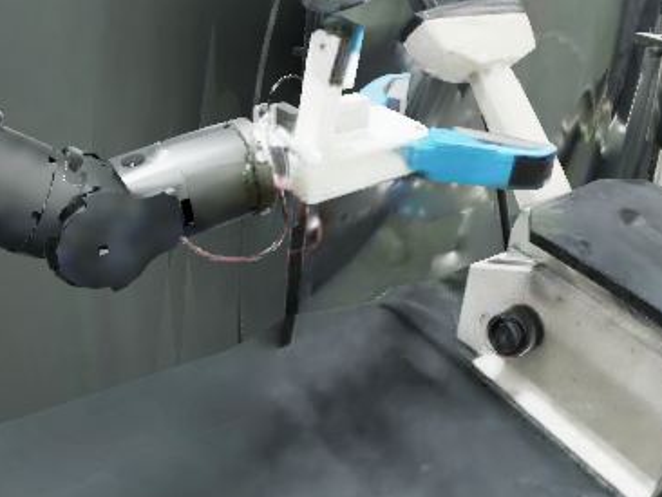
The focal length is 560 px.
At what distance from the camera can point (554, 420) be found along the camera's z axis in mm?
451

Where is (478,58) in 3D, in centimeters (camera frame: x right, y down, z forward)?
(13.2, -17.5, 48.2)

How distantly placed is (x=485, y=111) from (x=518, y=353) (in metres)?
0.22

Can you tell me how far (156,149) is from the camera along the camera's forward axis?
29.0 cm

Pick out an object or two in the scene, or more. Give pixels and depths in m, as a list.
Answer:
- microscope (595, 264): 0.359 m

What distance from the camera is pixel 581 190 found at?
18.24 inches

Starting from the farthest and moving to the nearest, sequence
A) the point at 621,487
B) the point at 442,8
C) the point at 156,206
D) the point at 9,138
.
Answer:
the point at 442,8, the point at 621,487, the point at 156,206, the point at 9,138

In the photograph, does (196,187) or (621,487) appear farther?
(621,487)

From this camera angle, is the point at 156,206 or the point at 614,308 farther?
the point at 614,308

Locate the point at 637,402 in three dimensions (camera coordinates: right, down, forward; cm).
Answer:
(23.9, 11.4, 38.1)

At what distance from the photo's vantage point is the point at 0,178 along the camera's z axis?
0.22 meters

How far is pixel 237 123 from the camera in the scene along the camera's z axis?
0.31m

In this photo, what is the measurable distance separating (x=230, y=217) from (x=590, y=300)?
0.29 metres

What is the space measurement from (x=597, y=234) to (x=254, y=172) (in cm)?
26.3

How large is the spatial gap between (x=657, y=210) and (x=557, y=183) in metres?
0.09

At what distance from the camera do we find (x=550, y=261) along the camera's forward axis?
473mm

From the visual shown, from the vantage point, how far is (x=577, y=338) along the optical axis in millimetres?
427

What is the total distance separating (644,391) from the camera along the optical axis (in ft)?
1.23
